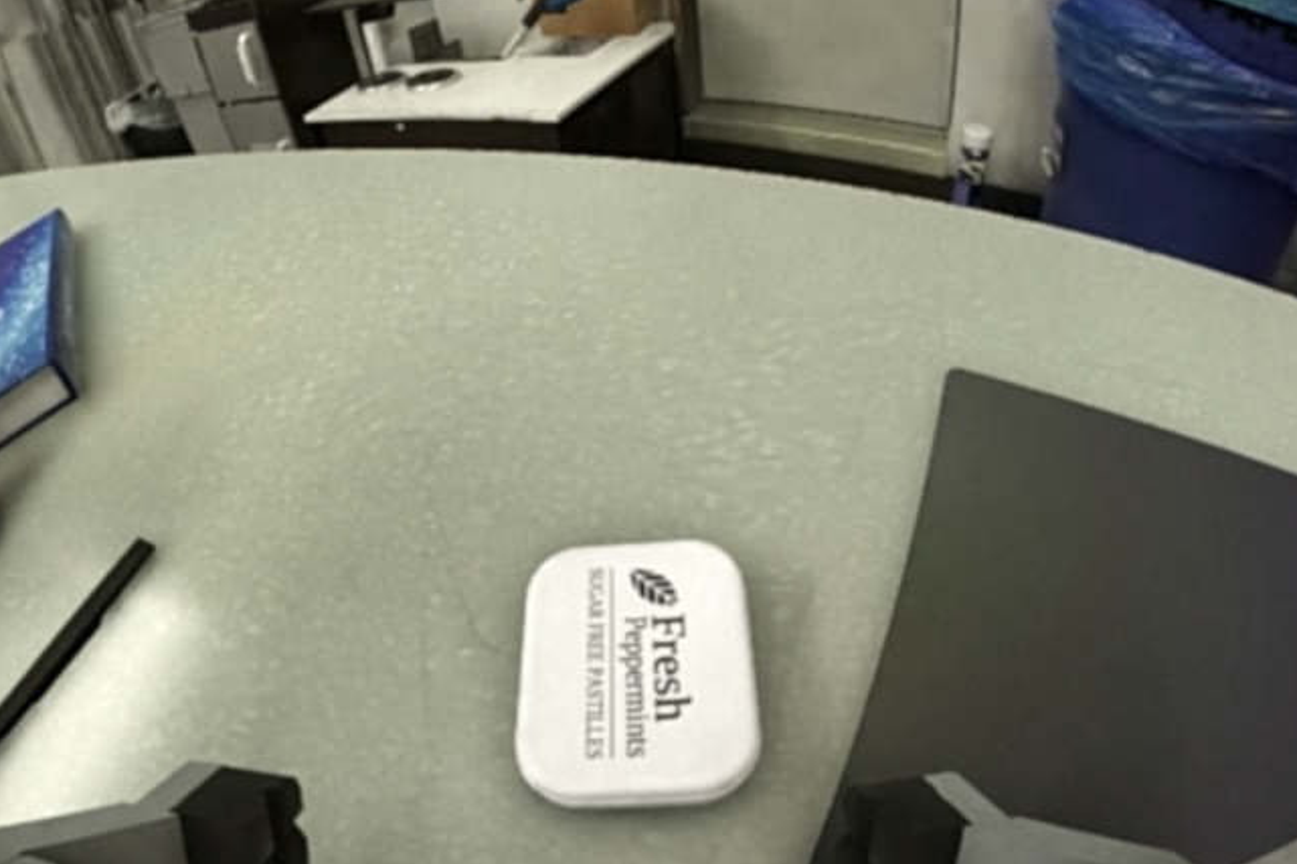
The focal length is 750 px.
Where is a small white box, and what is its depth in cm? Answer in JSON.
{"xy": [612, 723], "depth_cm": 14.1}
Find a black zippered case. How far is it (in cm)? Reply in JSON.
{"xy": [88, 610], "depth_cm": 19.1}
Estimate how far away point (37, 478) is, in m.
0.25
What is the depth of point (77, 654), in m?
0.18
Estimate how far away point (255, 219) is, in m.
0.37
